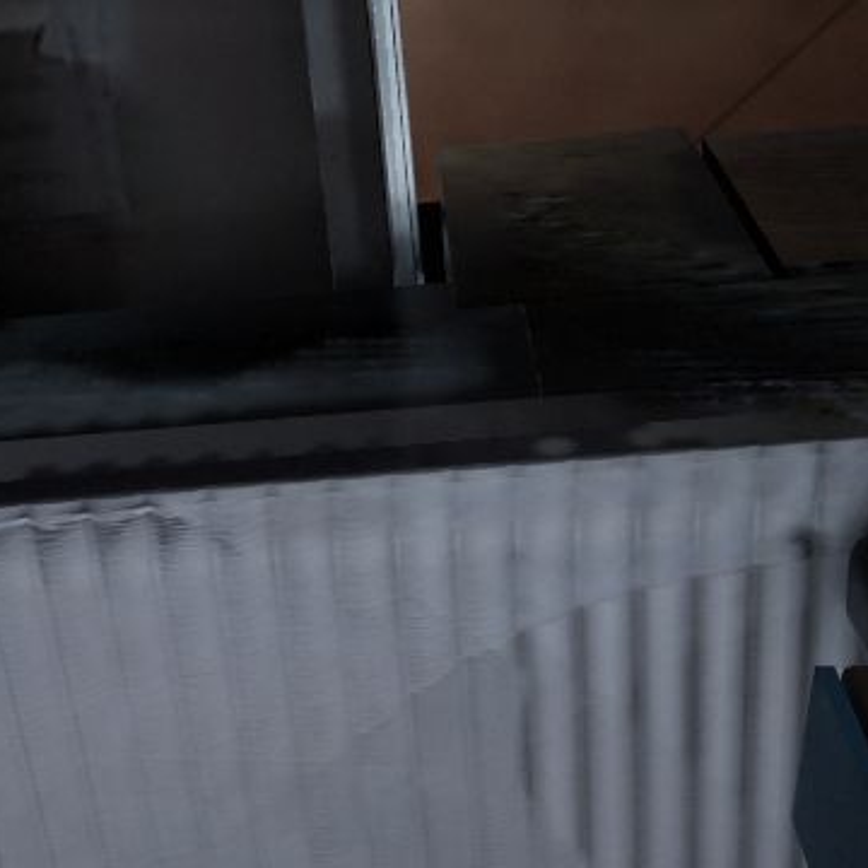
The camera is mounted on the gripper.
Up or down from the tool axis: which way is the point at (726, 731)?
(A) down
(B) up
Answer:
A
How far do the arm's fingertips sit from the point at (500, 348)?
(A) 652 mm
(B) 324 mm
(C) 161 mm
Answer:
C
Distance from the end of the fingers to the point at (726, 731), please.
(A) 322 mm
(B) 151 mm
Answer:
B
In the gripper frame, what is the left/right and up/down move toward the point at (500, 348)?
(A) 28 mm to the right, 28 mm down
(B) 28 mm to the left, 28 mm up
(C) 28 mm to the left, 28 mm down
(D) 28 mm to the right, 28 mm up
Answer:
A
